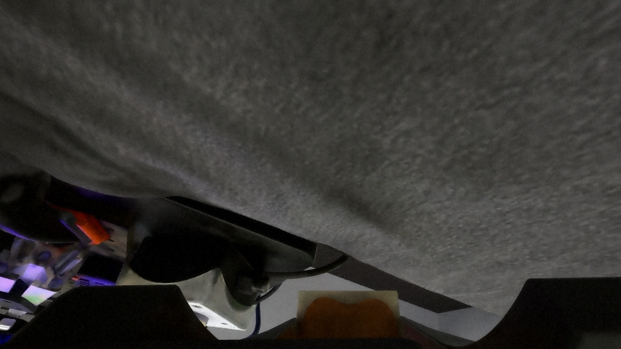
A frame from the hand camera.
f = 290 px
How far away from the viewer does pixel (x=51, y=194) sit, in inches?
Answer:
8.4
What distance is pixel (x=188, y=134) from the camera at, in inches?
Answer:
5.7
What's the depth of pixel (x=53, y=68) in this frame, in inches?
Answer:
5.1
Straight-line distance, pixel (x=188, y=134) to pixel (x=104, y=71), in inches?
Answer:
1.5
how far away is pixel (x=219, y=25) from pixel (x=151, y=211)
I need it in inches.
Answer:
6.3
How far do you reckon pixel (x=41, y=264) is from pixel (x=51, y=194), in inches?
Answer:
2.1
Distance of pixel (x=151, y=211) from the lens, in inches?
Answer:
8.6
